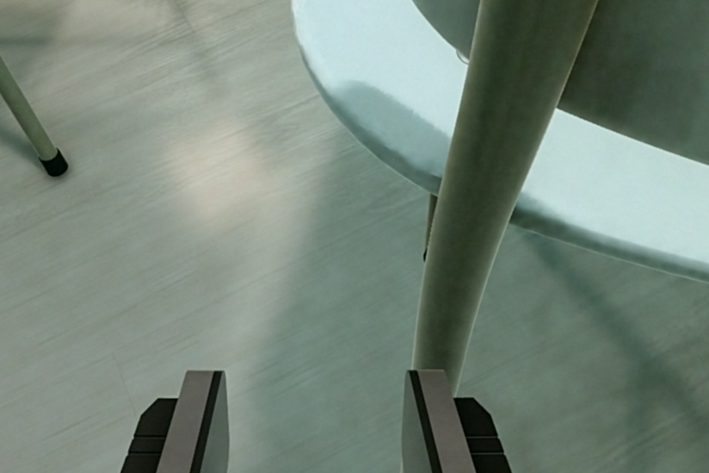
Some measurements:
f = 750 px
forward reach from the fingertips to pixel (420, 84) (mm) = 142
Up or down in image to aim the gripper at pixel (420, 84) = up
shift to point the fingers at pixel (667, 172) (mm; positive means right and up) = 121, 3
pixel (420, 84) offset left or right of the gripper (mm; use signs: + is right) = 36
